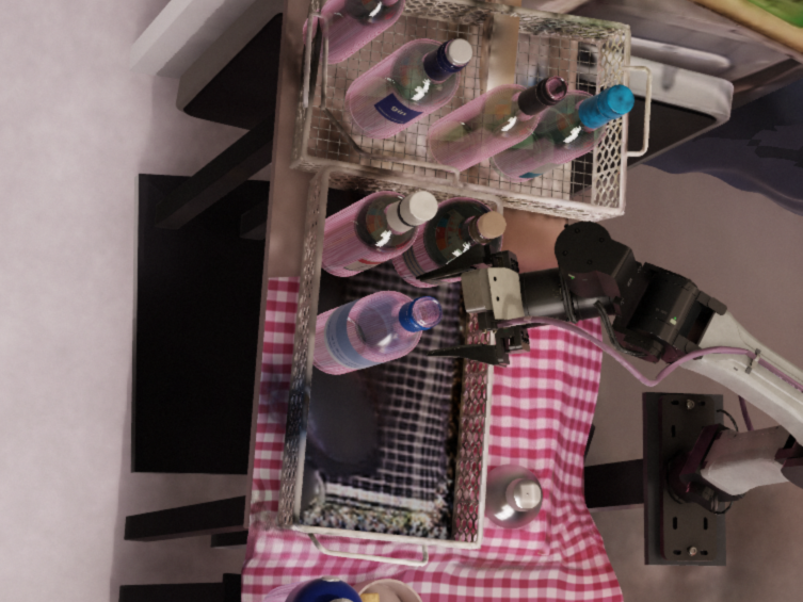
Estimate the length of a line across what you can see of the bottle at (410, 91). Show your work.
True size ~ 7.9 cm
Edges: (387, 56), (426, 115)
Apparent size = sqrt((426 - 387)**2 + (115 - 56)**2) = 71 px
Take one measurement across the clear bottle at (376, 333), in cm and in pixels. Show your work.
True size ~ 7.3 cm
Edges: (364, 297), (386, 362)
Apparent size = sqrt((386 - 364)**2 + (362 - 297)**2) = 69 px
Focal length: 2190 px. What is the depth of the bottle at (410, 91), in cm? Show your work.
Distance = focal length * true size / apparent size = 2190 * 7.9 / 71 = 243.7 cm
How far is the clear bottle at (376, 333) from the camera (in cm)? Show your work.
Distance = focal length * true size / apparent size = 2190 * 7.3 / 69 = 231.7 cm
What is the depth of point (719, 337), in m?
2.162
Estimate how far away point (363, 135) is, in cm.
256.4
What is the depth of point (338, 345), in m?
2.395
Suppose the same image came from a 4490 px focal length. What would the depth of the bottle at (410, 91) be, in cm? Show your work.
Distance = focal length * true size / apparent size = 4490 * 7.9 / 71 = 499.6 cm
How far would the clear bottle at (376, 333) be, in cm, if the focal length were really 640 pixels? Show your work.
Distance = focal length * true size / apparent size = 640 * 7.3 / 69 = 67.7 cm
